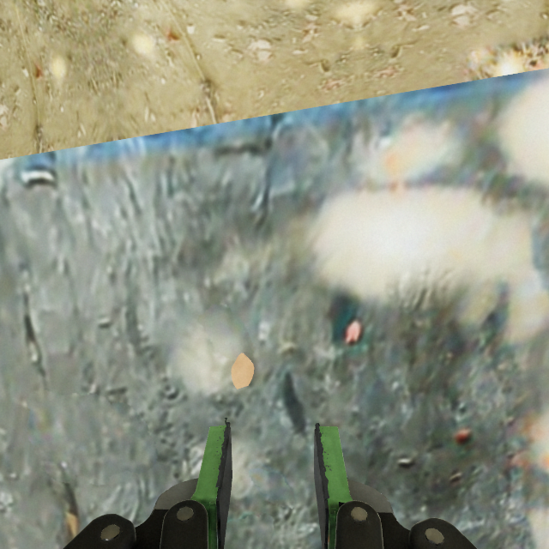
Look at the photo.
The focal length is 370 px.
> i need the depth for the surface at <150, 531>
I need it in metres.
0.102 m.
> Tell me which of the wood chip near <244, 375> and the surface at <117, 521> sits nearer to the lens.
The surface at <117, 521>.
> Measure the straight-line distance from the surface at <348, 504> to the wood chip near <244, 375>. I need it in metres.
0.090 m.
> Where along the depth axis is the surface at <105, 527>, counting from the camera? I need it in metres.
0.096 m.
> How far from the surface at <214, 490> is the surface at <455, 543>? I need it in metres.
0.066 m.
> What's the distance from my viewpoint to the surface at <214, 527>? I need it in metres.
0.108 m.
